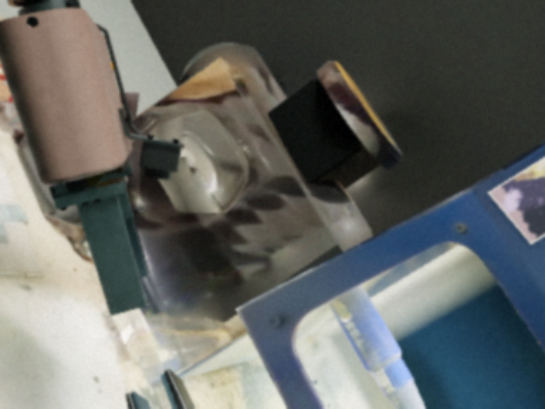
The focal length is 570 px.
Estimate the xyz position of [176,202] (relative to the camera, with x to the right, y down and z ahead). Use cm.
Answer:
(-10.0, -0.2, 59.5)

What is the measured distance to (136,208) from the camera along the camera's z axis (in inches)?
25.30

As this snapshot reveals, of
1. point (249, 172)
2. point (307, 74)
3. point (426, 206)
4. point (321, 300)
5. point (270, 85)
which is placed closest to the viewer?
point (321, 300)

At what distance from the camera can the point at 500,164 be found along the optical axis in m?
0.89

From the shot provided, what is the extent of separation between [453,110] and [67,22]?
763mm

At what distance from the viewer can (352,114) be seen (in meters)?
0.58

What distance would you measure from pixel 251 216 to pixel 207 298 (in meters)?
0.10

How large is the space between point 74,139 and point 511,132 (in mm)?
768

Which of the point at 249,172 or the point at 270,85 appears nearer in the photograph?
the point at 249,172

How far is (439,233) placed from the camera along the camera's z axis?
468mm

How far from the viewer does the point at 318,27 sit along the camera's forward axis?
1.05 metres

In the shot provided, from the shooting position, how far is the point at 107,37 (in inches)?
14.29

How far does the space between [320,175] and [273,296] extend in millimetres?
193

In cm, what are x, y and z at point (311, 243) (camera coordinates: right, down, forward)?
(3.8, 3.8, 55.6)

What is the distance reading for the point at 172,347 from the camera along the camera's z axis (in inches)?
22.98

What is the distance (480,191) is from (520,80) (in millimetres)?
500

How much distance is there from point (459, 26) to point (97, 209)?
0.79 m

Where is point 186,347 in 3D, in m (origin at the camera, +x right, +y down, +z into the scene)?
(-0.090, 0.150, 0.599)

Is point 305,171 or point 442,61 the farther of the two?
point 442,61

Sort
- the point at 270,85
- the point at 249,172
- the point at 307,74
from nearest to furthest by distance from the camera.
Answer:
the point at 249,172, the point at 270,85, the point at 307,74

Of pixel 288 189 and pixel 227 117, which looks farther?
pixel 227 117

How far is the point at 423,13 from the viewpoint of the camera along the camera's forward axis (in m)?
0.97

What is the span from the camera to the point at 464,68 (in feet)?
3.05
